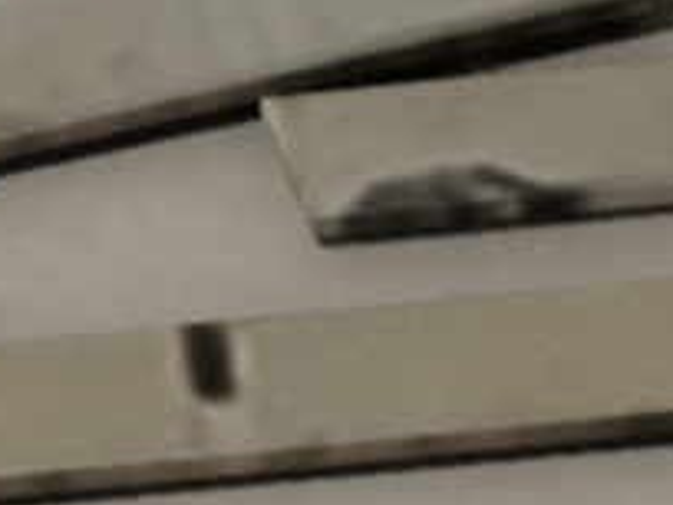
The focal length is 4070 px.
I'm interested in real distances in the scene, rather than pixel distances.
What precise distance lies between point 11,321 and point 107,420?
20mm

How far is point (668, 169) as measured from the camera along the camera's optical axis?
1.173 ft

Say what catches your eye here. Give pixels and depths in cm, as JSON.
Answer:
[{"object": "medium beige divider", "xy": [176, 407], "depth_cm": 33.7}, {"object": "short beige divider", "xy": [516, 169], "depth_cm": 35.9}]

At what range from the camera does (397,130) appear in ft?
1.192

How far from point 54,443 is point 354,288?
0.111ft

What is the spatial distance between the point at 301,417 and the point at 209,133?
43 mm

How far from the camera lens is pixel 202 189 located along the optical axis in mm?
364

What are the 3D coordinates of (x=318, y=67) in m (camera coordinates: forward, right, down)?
(0.369, -0.002, -0.017)

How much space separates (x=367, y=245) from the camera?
0.358 metres

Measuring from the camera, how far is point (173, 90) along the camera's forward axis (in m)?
0.367

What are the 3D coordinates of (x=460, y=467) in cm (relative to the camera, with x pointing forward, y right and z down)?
(33.7, 1.0, 1.8)

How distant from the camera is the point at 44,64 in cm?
37.0

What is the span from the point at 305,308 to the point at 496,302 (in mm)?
18

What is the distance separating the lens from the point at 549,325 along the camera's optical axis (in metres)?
0.343

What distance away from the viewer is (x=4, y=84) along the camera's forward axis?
1.208 feet
